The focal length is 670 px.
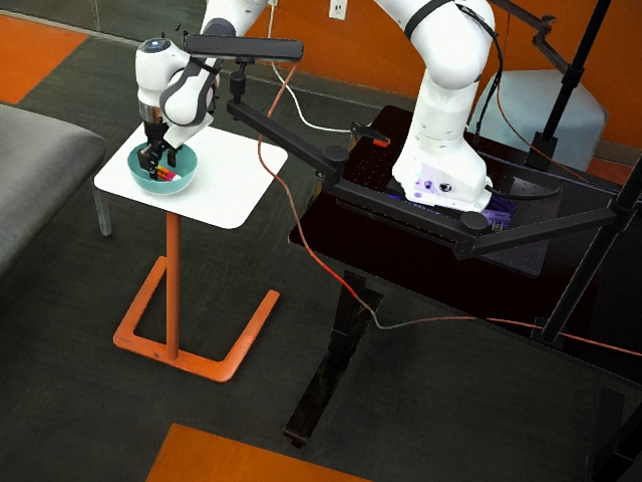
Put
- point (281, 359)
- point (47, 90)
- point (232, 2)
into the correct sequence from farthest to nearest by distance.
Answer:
point (47, 90), point (281, 359), point (232, 2)

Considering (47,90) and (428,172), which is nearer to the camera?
(428,172)

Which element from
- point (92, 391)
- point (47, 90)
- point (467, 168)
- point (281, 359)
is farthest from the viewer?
point (47, 90)

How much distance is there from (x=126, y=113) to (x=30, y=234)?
1208mm

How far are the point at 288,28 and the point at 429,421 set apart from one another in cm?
188.5

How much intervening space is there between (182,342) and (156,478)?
44.8cm

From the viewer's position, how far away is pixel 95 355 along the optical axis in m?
2.055

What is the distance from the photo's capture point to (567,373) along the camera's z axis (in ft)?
7.260

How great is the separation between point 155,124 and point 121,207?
1.054 meters

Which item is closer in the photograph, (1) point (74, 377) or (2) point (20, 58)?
(1) point (74, 377)

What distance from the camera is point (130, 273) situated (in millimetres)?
2302

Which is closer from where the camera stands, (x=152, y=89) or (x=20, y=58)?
(x=152, y=89)

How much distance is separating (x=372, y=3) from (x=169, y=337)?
1714 millimetres

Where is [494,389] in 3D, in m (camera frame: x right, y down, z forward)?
(0.549, 0.470, 2.135)

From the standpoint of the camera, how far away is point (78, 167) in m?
2.039

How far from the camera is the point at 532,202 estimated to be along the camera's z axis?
1548 mm

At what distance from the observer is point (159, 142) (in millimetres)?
1599

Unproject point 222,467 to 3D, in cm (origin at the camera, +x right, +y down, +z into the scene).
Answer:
(-27.2, 62.2, 184.8)

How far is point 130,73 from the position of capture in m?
3.169

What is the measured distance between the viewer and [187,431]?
191.2cm

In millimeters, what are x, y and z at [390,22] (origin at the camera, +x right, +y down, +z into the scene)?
(303, -947, 2920)

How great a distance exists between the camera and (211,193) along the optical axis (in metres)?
1.699

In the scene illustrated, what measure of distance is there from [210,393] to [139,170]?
713 mm
